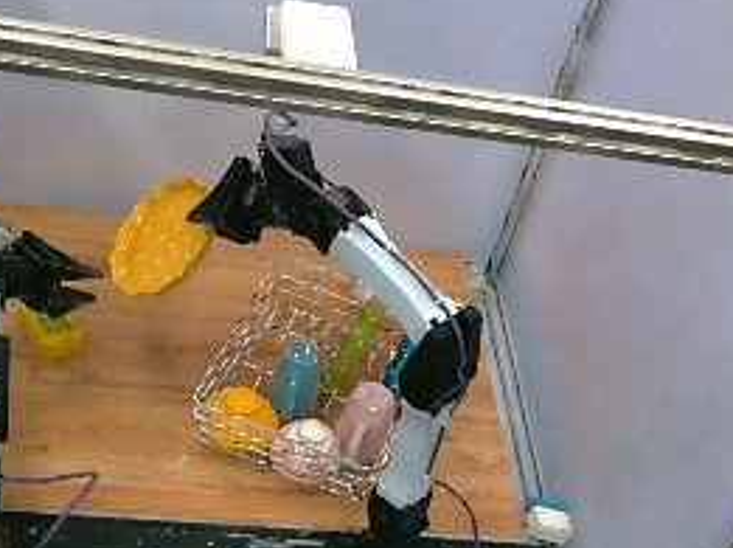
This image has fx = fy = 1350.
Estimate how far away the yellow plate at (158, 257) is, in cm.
195.0
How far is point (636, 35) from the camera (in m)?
2.083
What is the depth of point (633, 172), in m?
2.047
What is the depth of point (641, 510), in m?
1.914
